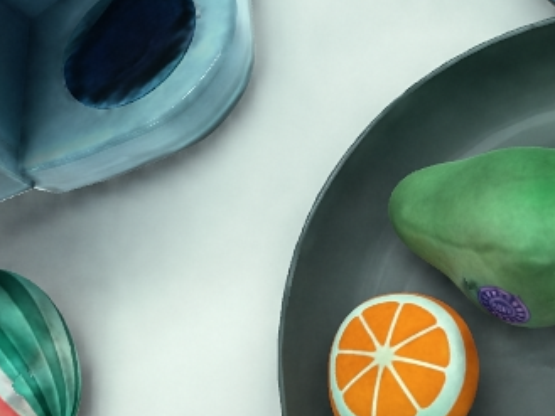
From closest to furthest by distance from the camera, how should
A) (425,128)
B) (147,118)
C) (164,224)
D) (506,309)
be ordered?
(506,309) < (425,128) < (147,118) < (164,224)

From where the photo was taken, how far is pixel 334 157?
0.33m

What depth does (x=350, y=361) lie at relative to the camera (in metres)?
0.24

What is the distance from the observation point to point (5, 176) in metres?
0.35

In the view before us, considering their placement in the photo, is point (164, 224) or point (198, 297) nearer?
point (198, 297)

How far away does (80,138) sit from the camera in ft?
1.12

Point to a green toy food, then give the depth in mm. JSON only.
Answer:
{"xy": [501, 226], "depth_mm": 216}

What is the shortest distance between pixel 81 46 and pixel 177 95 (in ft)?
0.27

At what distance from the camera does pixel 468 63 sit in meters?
0.28

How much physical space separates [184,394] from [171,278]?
0.06m

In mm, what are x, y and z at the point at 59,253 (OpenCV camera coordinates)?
(-120, 25, 378)

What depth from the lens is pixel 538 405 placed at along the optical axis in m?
0.24

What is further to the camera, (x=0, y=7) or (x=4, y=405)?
(x=0, y=7)

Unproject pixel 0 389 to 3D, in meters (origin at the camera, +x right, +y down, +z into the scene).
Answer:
(-0.119, 0.078, 0.299)

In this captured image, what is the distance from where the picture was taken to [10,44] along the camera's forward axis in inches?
14.82

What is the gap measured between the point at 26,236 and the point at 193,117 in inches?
5.23

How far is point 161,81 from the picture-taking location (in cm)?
33.3

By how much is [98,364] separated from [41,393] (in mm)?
39
